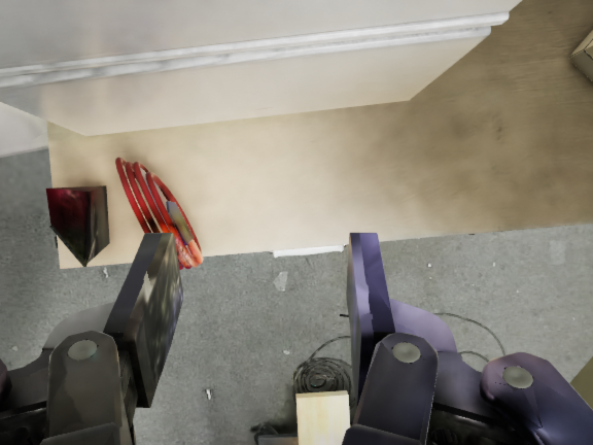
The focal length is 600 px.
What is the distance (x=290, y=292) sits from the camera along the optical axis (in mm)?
1649

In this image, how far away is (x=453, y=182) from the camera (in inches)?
29.87

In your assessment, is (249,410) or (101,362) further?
(249,410)

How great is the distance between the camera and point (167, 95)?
525mm

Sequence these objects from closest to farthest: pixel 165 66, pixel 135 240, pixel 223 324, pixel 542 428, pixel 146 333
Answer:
pixel 542 428 → pixel 146 333 → pixel 165 66 → pixel 135 240 → pixel 223 324

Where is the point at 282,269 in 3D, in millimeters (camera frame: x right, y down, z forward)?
(-37, 128, 1647)

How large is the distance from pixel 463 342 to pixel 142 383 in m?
1.649

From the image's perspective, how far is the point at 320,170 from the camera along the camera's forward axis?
0.752m

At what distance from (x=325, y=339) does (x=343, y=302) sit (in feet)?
0.369

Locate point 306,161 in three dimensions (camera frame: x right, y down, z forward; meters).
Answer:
(0.012, -0.076, 0.752)

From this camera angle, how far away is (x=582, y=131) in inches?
30.04

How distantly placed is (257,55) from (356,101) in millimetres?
254

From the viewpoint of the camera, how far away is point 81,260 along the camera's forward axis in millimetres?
637

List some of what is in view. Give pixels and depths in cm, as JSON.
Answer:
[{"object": "red black block", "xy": [86, 233], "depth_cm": 65.7}]

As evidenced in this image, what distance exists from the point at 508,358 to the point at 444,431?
0.062 feet

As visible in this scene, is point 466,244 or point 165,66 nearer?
point 165,66

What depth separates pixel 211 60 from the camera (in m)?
0.436

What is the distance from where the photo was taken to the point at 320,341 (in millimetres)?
1654
